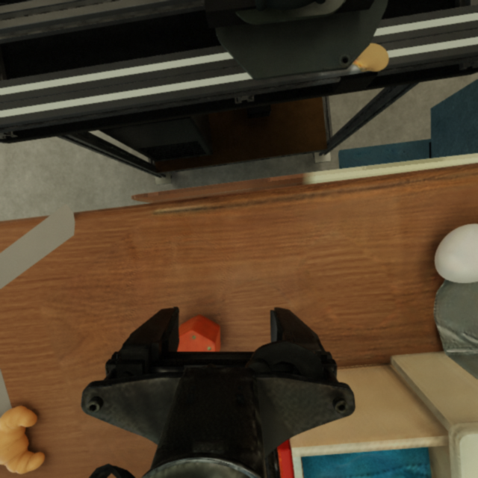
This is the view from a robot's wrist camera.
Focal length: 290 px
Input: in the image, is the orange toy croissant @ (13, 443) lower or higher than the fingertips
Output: The orange toy croissant @ (13, 443) is lower in the image.
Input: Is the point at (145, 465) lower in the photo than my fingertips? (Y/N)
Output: Y.
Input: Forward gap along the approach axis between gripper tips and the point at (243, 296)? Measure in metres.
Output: Projected onto the approach axis, the distance from the fingertips to the point at (243, 296) comes to 0.102 m.
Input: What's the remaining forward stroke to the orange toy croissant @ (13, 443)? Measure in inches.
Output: The approach depth from the fingertips to the orange toy croissant @ (13, 443) is about 3.4 in.
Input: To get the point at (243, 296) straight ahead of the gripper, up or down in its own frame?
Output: In the gripper frame, pointing straight at the point at (243, 296) requires the gripper to move down.
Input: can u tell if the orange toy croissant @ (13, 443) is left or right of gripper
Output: To bring the tool in line with the orange toy croissant @ (13, 443), nudge it left.
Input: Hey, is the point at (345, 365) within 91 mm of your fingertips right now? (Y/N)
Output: N
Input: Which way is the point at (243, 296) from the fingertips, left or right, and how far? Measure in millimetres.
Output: The off-center distance of the point at (243, 296) from the gripper centerline is 12 mm right.
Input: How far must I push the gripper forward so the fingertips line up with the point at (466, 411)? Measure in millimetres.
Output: Along where the gripper points, the separation between its tips and the point at (466, 411) is 13 mm.
